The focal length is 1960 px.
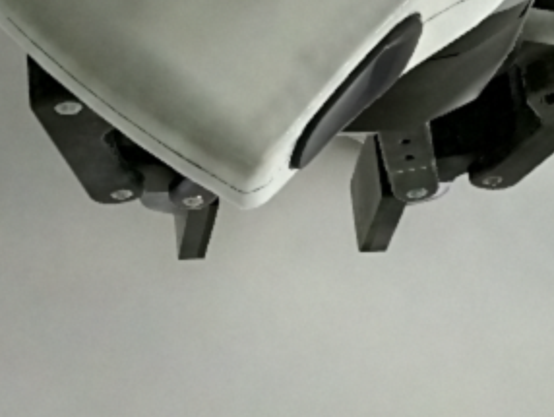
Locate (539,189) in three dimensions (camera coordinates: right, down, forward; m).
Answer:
(0.093, -0.007, 0.690)

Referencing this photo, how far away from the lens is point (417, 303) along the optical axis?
64.1 cm

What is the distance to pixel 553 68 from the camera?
45.2 cm

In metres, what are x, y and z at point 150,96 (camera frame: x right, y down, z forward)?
(-0.021, -0.018, 0.321)

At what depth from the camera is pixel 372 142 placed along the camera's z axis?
0.511m

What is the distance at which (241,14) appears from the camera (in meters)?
0.321

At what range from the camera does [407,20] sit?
326 millimetres

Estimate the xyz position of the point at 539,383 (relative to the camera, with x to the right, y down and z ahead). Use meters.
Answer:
(0.084, 0.056, 0.622)

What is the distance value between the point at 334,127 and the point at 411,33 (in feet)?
0.070

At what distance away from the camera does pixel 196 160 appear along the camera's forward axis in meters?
0.323

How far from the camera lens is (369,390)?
61.0cm

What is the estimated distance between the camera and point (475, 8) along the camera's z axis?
34.4 cm

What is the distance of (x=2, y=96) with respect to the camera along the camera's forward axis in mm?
689
